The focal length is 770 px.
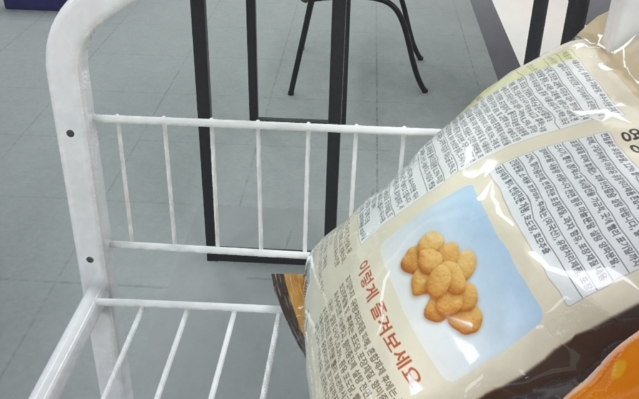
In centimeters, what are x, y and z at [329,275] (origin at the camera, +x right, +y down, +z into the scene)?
(0.4, 3.1, 31.5)

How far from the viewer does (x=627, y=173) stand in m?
0.253

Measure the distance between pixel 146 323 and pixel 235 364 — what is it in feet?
0.837

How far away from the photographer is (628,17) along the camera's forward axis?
0.317 meters

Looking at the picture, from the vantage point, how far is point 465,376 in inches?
9.73

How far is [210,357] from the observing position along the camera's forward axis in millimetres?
1679

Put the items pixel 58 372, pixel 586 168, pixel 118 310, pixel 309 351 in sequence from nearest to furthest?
pixel 586 168, pixel 309 351, pixel 58 372, pixel 118 310

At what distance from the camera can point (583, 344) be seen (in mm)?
235

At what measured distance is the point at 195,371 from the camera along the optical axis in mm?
1641

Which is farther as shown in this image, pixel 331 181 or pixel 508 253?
pixel 331 181

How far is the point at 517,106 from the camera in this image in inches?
12.12

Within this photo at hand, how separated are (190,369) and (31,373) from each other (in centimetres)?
33.6

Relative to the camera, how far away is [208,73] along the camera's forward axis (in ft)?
5.661

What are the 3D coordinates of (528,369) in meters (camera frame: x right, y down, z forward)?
(0.065, 0.053, 0.239)

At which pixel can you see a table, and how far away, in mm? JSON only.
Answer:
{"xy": [341, 12], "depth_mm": 1621}

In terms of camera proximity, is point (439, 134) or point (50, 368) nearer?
point (439, 134)

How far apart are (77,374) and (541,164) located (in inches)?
60.37

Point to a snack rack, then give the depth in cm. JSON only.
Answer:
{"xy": [76, 153], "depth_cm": 37.1}

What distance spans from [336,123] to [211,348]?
579 mm
